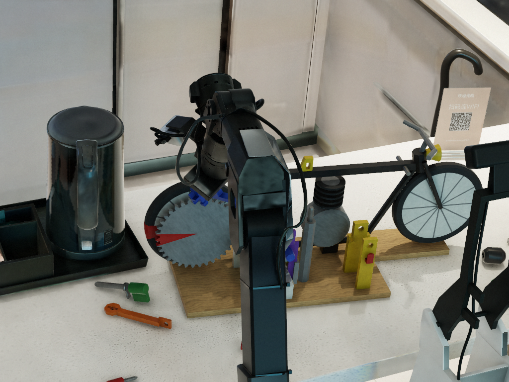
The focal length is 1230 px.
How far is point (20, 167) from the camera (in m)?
3.696
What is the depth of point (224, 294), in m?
2.147
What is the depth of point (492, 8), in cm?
324.5
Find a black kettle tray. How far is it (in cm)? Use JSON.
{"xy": [132, 259], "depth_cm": 222.3}
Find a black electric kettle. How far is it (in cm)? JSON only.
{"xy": [85, 185], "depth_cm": 205.1}
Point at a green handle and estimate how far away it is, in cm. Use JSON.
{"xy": [140, 295], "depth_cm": 211.7}
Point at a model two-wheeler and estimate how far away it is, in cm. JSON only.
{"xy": [422, 217], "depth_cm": 227.7}
